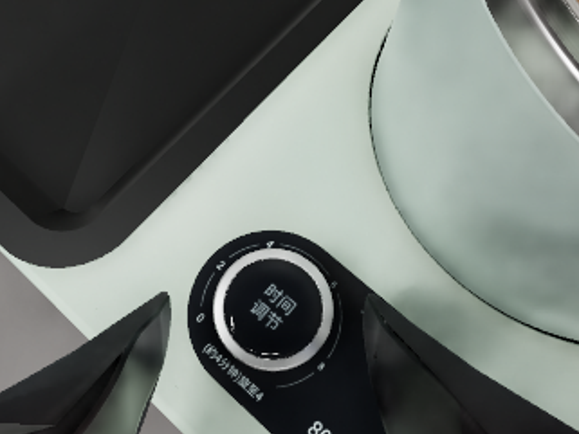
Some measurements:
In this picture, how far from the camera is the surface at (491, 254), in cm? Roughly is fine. About 12 centimetres.
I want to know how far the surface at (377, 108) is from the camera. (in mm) About 157 millimetres.
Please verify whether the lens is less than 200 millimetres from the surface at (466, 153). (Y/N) Y.
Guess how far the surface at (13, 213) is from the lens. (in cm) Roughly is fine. About 15 centimetres.
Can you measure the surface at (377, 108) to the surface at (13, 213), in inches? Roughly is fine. About 5 inches.
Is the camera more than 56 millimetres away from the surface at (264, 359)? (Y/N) Y.
